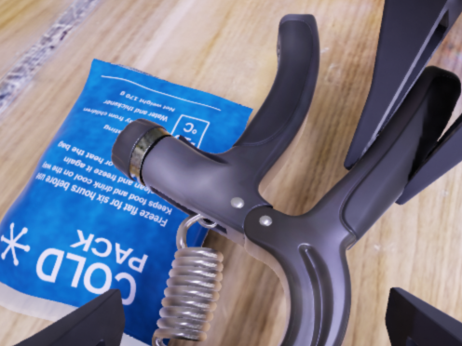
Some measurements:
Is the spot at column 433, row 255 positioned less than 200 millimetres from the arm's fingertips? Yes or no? Yes.
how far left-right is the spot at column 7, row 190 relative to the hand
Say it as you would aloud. One hundred fifty-seven millimetres to the left.
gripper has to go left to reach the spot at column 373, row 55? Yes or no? No.
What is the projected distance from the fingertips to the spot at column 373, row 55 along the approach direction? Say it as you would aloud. Two hundred seventeen millimetres.
